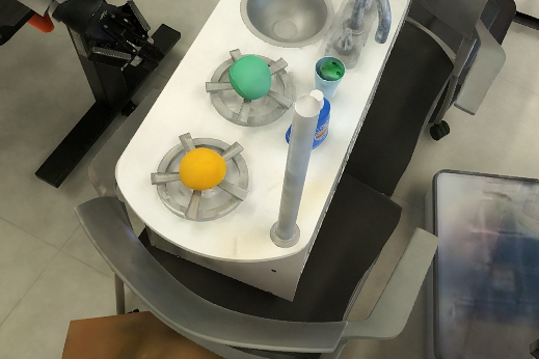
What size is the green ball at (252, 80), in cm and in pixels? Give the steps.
Physical size: about 6.7 cm
Edges: (241, 58), (260, 97)
Apparent size = sqrt((260 - 241)^2 + (97 - 58)^2) = 43 px
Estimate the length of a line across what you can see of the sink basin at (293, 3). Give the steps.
Physical size: about 16.4 cm
Edges: (240, 10), (334, 10)
Apparent size = 334 - 240 = 94 px
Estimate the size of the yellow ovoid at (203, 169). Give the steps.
Physical size: about 6.2 cm
Edges: (181, 159), (222, 179)
Apparent size = sqrt((222 - 181)^2 + (179 - 159)^2) = 46 px
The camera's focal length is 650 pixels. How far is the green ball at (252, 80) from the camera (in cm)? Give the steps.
Depth = focal length * physical size / apparent size = 650 * 6.7 / 43 = 101.3 cm
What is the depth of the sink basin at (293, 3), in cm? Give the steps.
Depth = focal length * physical size / apparent size = 650 * 16.4 / 94 = 113.4 cm
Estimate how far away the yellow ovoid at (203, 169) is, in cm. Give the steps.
Depth = focal length * physical size / apparent size = 650 * 6.2 / 46 = 87.6 cm
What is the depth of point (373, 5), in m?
1.156
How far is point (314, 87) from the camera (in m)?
1.048
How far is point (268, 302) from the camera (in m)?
1.320
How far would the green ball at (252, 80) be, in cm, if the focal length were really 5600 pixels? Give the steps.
Depth = focal length * physical size / apparent size = 5600 * 6.7 / 43 = 872.6 cm
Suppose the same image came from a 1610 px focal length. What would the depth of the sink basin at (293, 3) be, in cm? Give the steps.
Depth = focal length * physical size / apparent size = 1610 * 16.4 / 94 = 280.9 cm
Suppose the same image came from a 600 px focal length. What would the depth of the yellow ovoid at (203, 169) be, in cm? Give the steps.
Depth = focal length * physical size / apparent size = 600 * 6.2 / 46 = 80.9 cm
